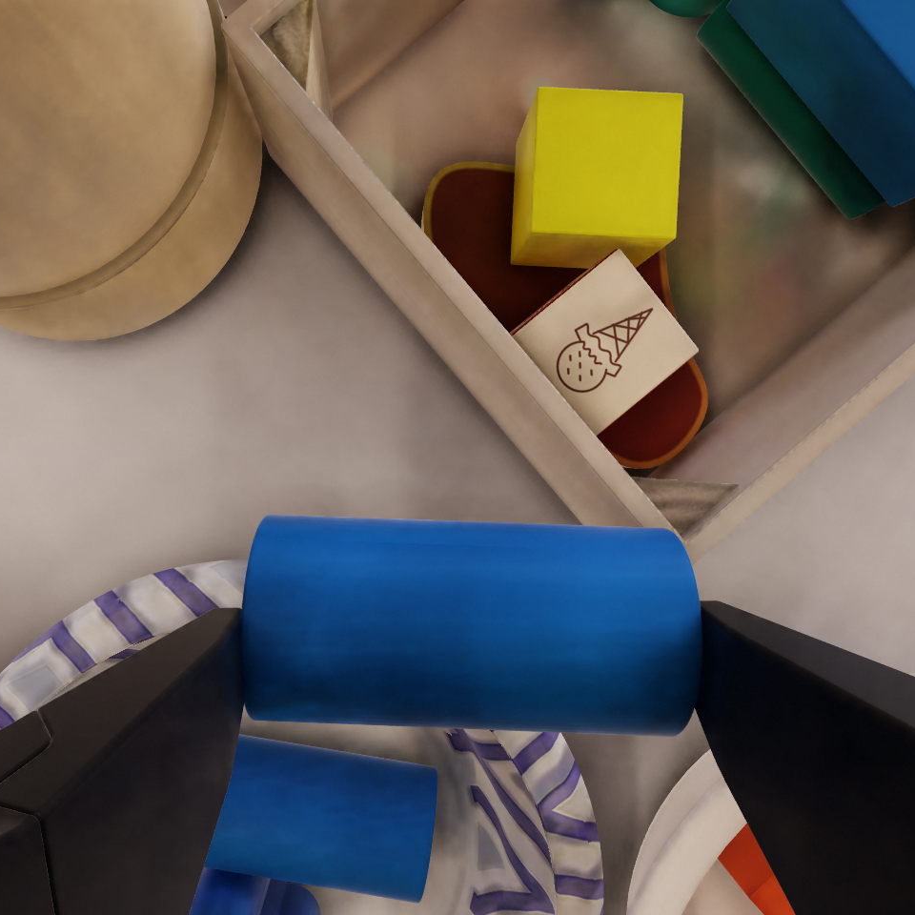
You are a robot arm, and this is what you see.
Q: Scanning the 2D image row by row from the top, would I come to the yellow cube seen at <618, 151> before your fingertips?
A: Yes.
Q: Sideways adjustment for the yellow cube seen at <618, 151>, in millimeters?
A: Estimate: 37 millimeters to the right.
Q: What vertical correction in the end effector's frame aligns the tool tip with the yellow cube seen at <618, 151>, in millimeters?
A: Move 69 millimeters up.
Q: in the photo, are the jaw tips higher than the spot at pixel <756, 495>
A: No.
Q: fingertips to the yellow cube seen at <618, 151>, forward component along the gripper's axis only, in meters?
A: Something like 0.070 meters.
